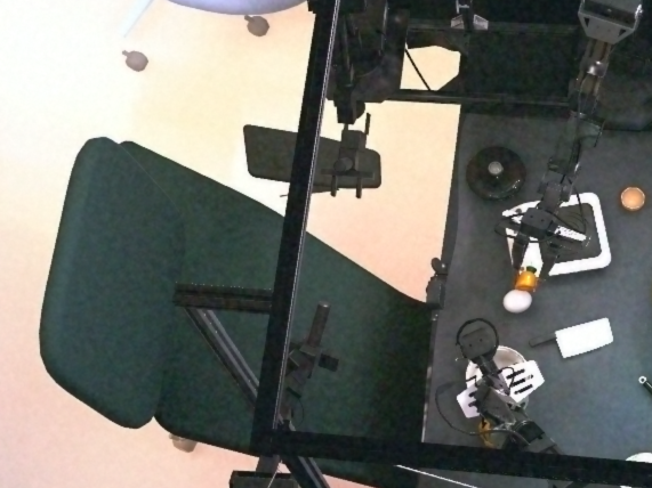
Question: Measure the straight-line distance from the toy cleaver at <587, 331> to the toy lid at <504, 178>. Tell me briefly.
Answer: I'd say 35 cm.

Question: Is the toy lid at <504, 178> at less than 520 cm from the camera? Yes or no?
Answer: Yes.

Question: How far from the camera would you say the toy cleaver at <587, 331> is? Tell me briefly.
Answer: 268 cm from the camera.

